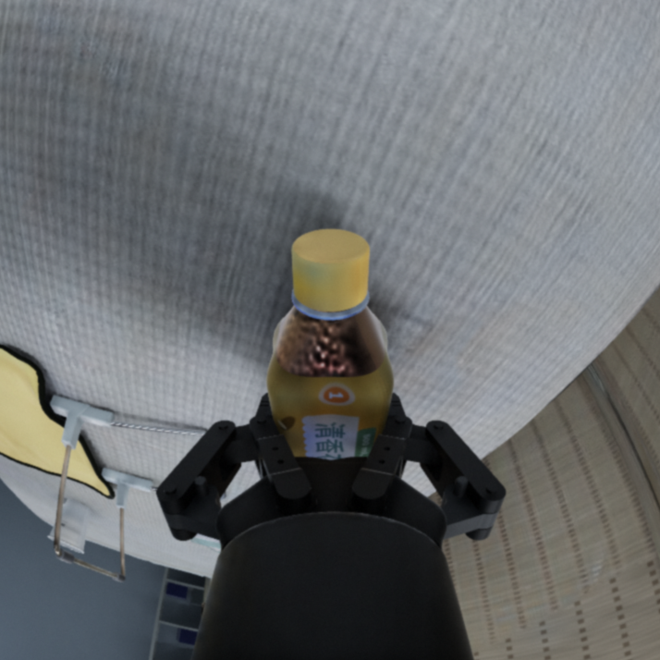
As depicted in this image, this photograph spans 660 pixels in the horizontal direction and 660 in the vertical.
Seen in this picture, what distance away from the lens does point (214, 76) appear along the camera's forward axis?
0.392ft

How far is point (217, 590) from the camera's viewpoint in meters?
0.07

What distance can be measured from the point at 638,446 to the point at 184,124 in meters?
0.70

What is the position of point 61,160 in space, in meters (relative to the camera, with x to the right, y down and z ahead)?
(-0.139, -0.089, 0.138)

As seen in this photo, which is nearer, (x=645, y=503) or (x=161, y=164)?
(x=161, y=164)

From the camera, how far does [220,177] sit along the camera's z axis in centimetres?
15.0

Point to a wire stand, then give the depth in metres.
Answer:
(73,420), 0.255 metres

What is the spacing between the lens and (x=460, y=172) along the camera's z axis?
14.5cm

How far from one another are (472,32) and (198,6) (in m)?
0.11

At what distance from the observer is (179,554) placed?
64.8 cm

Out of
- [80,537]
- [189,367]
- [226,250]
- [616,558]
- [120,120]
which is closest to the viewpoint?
[120,120]

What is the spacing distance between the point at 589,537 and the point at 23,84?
0.82 meters

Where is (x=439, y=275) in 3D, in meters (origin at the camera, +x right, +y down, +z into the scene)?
(0.057, -0.029, 0.180)

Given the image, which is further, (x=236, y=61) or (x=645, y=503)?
(x=645, y=503)

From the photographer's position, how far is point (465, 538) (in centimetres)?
60.4

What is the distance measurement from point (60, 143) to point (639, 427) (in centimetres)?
75.9

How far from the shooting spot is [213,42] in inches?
4.29

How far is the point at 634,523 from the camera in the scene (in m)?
0.38
